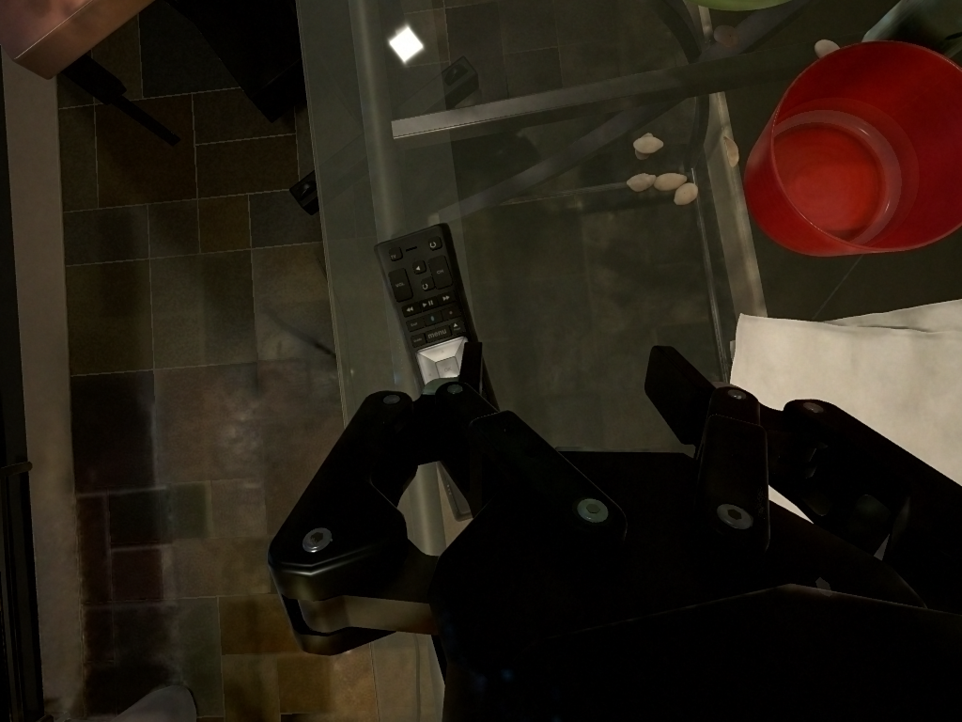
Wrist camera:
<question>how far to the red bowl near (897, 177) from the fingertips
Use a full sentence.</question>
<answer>Measured from the fingertips, the red bowl near (897, 177) is 27.8 centimeters away.</answer>
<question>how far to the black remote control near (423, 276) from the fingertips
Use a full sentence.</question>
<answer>Measured from the fingertips, the black remote control near (423, 276) is 12.0 centimeters away.</answer>
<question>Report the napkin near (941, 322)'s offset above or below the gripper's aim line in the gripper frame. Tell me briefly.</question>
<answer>It's 1.7 centimeters down in the gripper's frame.</answer>
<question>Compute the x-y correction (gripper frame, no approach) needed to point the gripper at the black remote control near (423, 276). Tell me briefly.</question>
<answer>You'd move 7.4 centimeters left and 1.1 centimeters up.</answer>
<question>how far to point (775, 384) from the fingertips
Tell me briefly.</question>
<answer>Measured from the fingertips, point (775, 384) is 17.6 centimeters away.</answer>
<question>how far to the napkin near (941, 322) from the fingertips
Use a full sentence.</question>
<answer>Measured from the fingertips, the napkin near (941, 322) is 27.7 centimeters away.</answer>
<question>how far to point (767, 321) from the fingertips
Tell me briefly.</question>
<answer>Measured from the fingertips, point (767, 321) is 17.7 centimeters away.</answer>
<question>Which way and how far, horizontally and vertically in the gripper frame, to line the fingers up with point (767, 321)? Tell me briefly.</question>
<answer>It's 15.1 centimeters right and 1.8 centimeters down.</answer>
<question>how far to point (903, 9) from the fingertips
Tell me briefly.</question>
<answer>Measured from the fingertips, point (903, 9) is 31.0 centimeters away.</answer>
